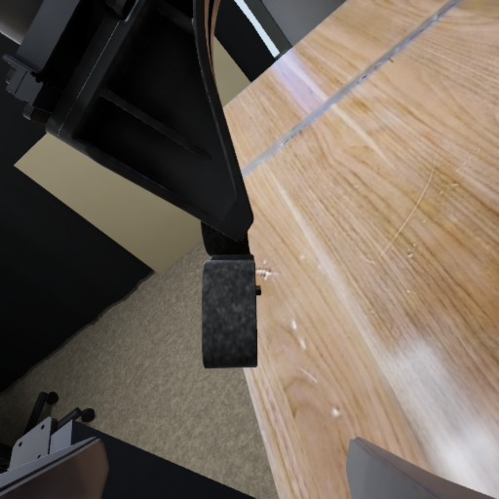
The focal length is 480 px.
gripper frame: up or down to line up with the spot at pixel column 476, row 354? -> Down
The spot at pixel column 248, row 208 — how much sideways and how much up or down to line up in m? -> Right by 0.005 meters, then up by 0.016 meters
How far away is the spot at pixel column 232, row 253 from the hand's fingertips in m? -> 0.111 meters
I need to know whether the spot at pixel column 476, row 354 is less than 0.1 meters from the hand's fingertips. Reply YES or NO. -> NO
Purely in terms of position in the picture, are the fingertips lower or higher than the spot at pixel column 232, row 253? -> Lower
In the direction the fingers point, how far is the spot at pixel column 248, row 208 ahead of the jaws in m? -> 0.105 meters
